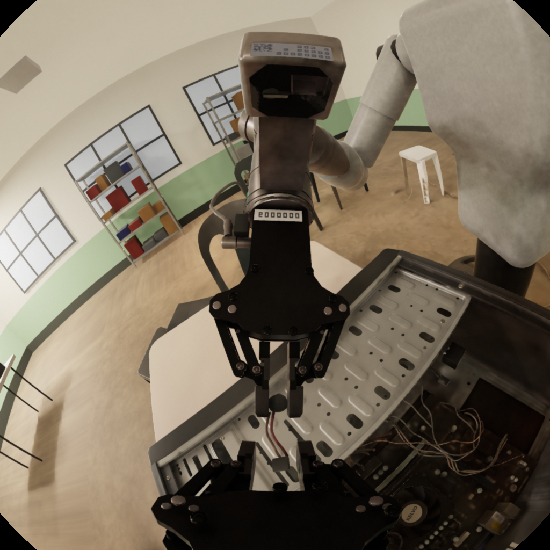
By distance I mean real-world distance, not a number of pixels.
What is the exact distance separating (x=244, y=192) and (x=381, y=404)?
24.6 cm

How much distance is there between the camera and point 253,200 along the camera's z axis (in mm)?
190

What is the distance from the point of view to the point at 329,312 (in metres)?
0.154

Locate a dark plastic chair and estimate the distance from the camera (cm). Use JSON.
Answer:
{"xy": [207, 230], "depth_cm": 113.5}

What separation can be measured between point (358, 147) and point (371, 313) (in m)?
0.357

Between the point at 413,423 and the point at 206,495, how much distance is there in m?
0.317

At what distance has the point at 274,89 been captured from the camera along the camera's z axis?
0.094 meters

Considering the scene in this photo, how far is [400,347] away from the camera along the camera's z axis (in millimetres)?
223

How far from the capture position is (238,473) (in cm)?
8.9

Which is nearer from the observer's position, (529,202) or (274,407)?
(274,407)

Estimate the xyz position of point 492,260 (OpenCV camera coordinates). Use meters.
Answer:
(0.359, -0.024, 0.304)

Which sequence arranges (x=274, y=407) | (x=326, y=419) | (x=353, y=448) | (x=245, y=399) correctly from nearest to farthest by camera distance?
(x=274, y=407) → (x=353, y=448) → (x=326, y=419) → (x=245, y=399)

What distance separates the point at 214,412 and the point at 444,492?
1.010 ft

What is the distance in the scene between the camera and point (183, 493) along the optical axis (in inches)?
2.74

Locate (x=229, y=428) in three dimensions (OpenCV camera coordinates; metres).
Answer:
(-0.049, 0.163, 0.228)

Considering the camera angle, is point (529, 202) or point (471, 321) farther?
point (471, 321)

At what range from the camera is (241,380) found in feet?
0.858

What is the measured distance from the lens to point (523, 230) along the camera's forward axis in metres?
0.204
